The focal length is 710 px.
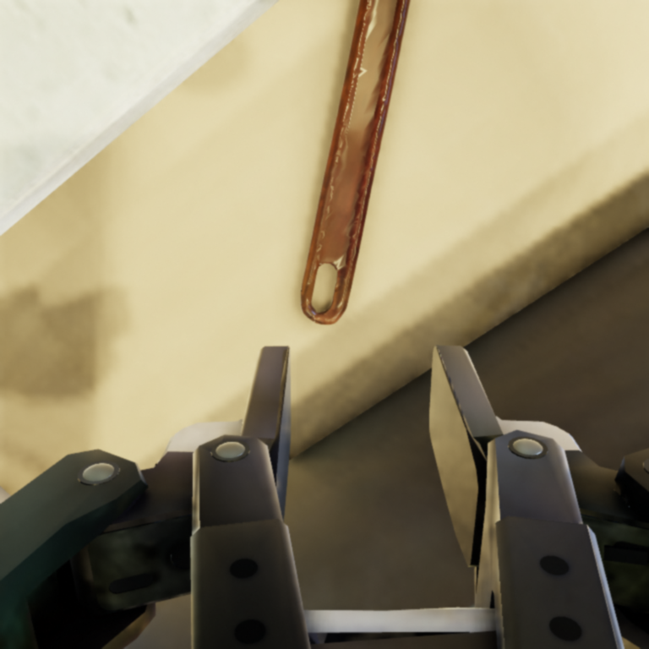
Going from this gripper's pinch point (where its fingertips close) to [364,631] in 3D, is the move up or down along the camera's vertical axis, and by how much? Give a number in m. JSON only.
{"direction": "down", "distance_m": 0.021}

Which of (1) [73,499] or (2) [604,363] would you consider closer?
(1) [73,499]

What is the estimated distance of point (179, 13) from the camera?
0.313 ft

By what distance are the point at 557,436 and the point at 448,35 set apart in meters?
0.198

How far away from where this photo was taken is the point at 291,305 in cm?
31.4

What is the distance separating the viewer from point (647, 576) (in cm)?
10.3

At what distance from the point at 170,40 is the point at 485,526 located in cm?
8.0

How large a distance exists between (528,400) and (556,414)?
1.7 cm

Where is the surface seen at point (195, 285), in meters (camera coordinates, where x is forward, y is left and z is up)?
(0.310, 0.056, 0.017)

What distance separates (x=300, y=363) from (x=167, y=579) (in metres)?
0.221

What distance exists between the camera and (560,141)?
0.286 metres

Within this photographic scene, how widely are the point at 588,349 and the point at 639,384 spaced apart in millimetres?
34

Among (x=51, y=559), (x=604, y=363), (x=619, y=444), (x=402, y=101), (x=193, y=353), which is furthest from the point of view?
(x=193, y=353)

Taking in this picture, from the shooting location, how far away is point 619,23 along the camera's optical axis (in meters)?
0.269

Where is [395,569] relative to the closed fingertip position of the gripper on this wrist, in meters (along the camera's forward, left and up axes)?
(0.080, -0.015, -0.067)

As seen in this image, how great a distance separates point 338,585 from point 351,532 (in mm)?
24

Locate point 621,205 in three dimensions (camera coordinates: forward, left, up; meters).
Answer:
(0.296, -0.124, 0.050)

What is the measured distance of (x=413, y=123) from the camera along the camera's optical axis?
0.283 metres

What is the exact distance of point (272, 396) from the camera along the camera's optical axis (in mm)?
128

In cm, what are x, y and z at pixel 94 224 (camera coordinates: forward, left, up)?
(30.0, 9.7, 4.2)

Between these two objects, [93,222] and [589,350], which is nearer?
[589,350]

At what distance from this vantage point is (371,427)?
0.320 m

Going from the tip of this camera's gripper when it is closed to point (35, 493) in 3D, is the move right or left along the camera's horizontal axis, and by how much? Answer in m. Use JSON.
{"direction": "left", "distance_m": 0.048}

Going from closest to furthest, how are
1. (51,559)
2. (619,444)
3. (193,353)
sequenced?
(51,559) → (619,444) → (193,353)

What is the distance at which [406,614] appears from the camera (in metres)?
0.082

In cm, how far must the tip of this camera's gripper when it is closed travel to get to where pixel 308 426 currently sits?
18.8

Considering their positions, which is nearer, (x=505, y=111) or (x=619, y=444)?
(x=619, y=444)
